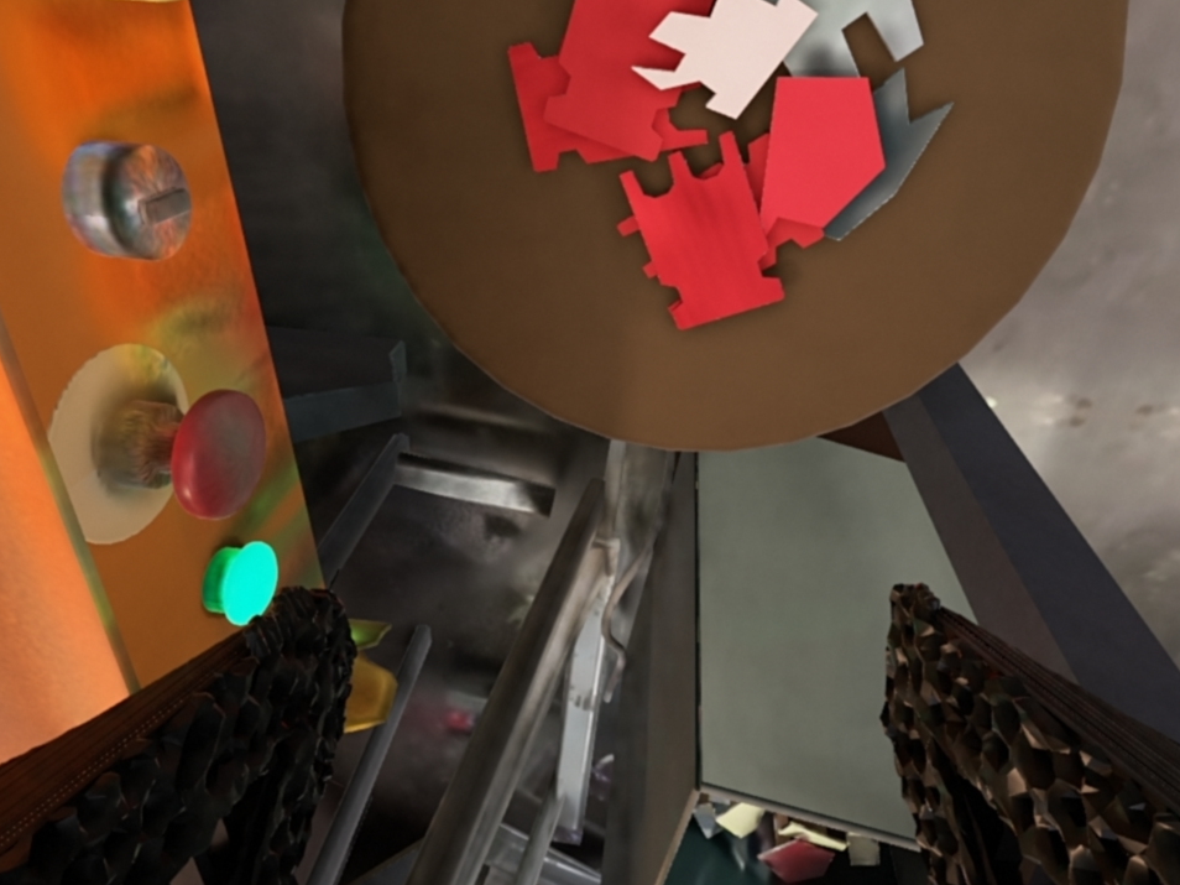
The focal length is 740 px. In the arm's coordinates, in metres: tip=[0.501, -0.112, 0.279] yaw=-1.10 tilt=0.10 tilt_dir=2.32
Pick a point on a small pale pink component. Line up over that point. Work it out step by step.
Small pale pink component: pixel (741, 51)
Where the gripper would land: (668, 189)
Gap right in the image ≈ 0.026 m
Gap up in the image ≈ 0.054 m
Image right, in the arm's axes = (cos(yaw), sin(yaw)) = (cos(-1.10), sin(-1.10)) = (0.454, -0.891)
Image up, in the arm's axes = (-sin(yaw), cos(yaw)) = (0.891, 0.454)
Move = gap right · image right + gap up · image up = 0.026 · (0.454, -0.891) + 0.054 · (0.891, 0.454) = (0.060, 0.001) m
Goal = tip + move = (0.501, -0.112) + (0.060, 0.001) = (0.561, -0.111) m
Distance to move = √(0.060² + 0.001²) = 0.060 m
Lined up already (within 0.02 m)? 0.060 ≥ 0.02, so no
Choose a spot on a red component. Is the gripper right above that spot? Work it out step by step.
Red component: pixel (688, 255)
Where the gripper would land: (668, 189)
Gap right in the image ≈ 0.010 m
Gap up in the image ≈ -0.027 m
Image right, in the arm's axes = (cos(yaw), sin(yaw)) = (cos(-1.10), sin(-1.10)) = (0.454, -0.891)
Image up, in the arm's axes = (-sin(yaw), cos(yaw)) = (0.891, 0.454)
Move = gap right · image right + gap up · image up = 0.010 · (0.454, -0.891) + (-0.027) · (0.891, 0.454) = (-0.020, -0.021) m
Goal = tip + move = (0.501, -0.112) + (-0.020, -0.021) = (0.481, -0.133) m
Distance to move = √((-0.020)² + (-0.021)²) = 0.029 m
Lined up (within 0.02 m)? 0.029 ≥ 0.02, so no
